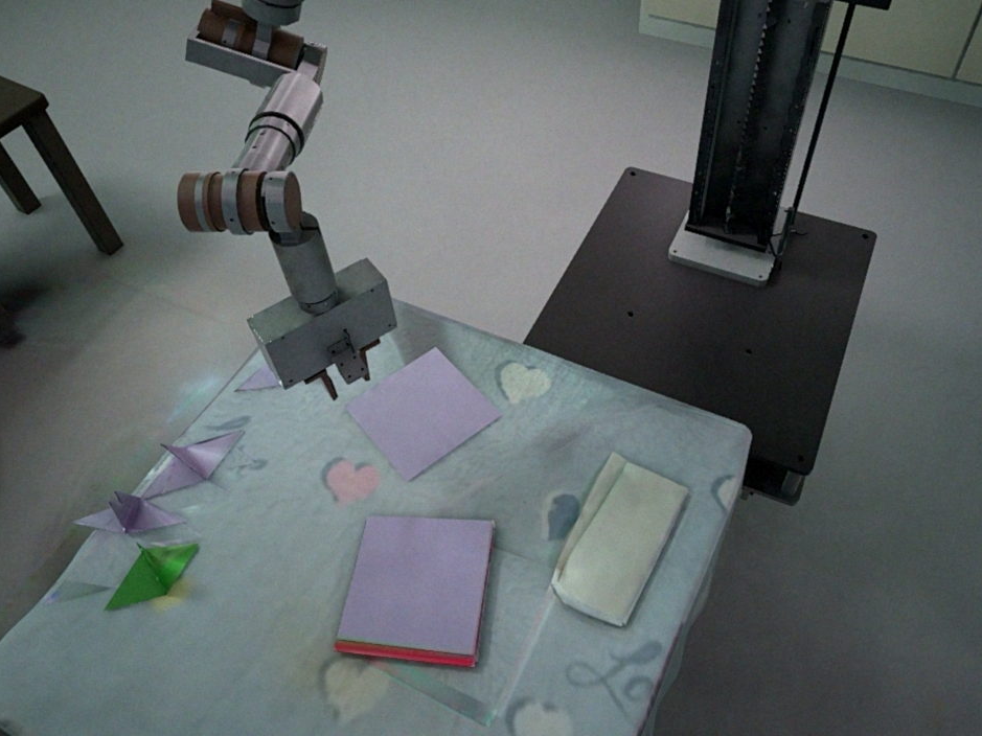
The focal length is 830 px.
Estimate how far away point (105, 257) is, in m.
1.985
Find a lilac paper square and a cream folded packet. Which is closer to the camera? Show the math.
Lilac paper square: pixel (394, 414), depth ≈ 109.2 cm
Cream folded packet: pixel (604, 588), depth ≈ 92.5 cm
Comparison: 92.5 < 109.2
Answer: cream folded packet
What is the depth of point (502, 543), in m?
0.976
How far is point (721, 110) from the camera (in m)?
1.245
